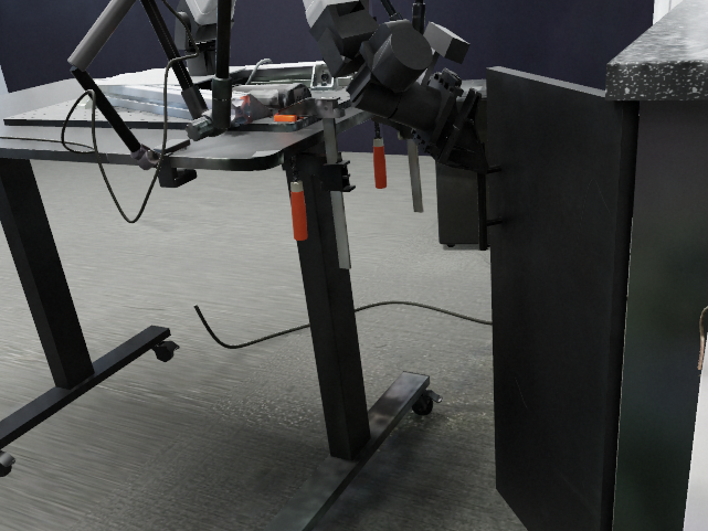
the spot at (386, 288) depth estimate ... 7.8 feet
measured depth of the cabinet door at pixel (542, 324) ... 3.3 feet
farther from viewpoint the spot at (476, 252) vs the spot at (698, 324) ... the spot at (476, 252)
camera-to-spot at (612, 394) distance ... 2.9 feet
dist the cabinet door at pixel (542, 324) to the spot at (139, 274) ... 6.6 feet
camera depth of the spot at (529, 288) ... 3.4 feet
the spot at (264, 267) depth (from camera) ... 8.7 feet
